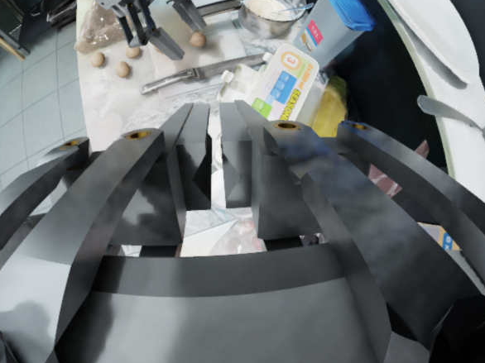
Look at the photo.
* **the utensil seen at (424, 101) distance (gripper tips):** 16.4 cm.
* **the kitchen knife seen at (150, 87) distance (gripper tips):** 35.3 cm.
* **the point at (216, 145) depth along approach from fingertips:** 29.1 cm.
